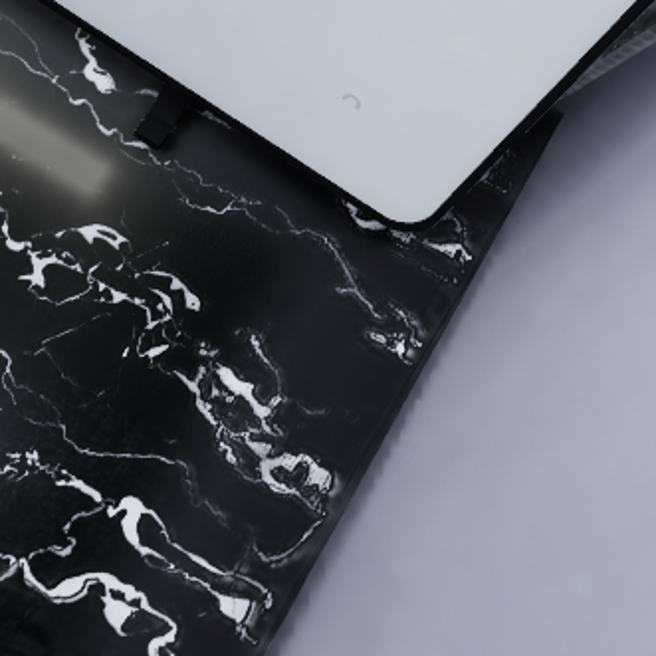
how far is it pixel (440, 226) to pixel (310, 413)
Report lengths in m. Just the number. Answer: 0.134
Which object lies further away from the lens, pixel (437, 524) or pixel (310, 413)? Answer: pixel (310, 413)
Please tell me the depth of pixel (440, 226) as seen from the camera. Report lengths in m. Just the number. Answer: 0.427
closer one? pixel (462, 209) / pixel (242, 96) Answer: pixel (242, 96)
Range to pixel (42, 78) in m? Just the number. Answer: 0.377
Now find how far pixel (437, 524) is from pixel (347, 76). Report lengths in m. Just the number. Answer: 0.212
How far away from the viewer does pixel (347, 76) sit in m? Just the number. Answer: 0.339
